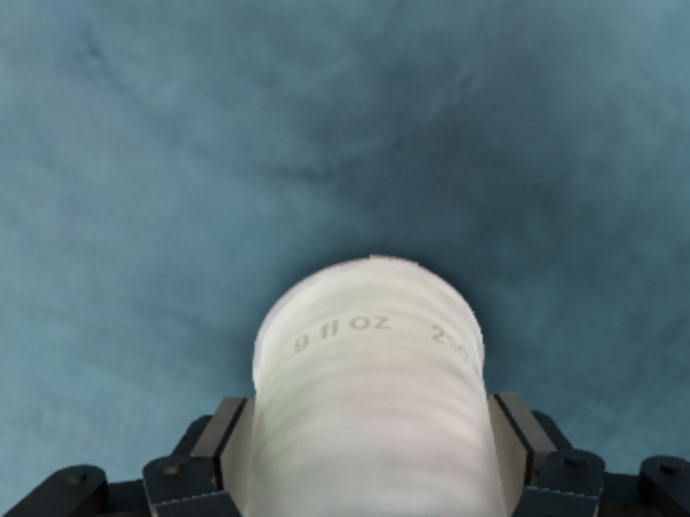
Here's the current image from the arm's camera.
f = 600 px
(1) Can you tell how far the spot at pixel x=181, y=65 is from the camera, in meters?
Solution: approximately 0.142 m
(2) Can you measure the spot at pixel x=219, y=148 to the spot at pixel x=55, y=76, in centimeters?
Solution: approximately 4.9 cm
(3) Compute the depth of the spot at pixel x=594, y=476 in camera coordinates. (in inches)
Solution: approximately 3.9 in
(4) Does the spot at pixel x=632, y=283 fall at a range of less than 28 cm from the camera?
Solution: yes
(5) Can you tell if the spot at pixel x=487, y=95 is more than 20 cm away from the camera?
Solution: no
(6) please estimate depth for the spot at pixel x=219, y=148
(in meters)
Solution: approximately 0.151 m
